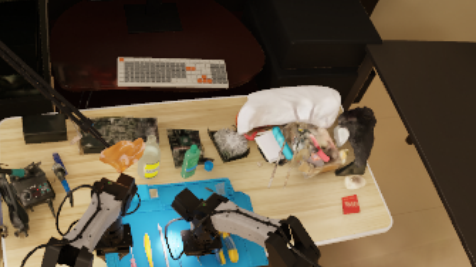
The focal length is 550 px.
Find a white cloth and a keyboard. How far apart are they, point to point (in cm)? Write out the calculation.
White cloth: at (266, 110), depth: about 176.5 cm
Keyboard: at (142, 74), depth: about 187.0 cm
Difference in the image plane: about 48.0 cm
Depth difference = 187.0 - 176.5 = 10.5 cm
Total distance = sqrt(difference in the image plane^2 + depth difference^2) = sqrt(48.0^2 + 10.5^2) = 49.1 cm
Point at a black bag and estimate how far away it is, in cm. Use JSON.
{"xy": [360, 142], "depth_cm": 186.5}
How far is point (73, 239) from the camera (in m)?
0.936
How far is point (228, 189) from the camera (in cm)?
163.5
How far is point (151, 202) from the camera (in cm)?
153.5
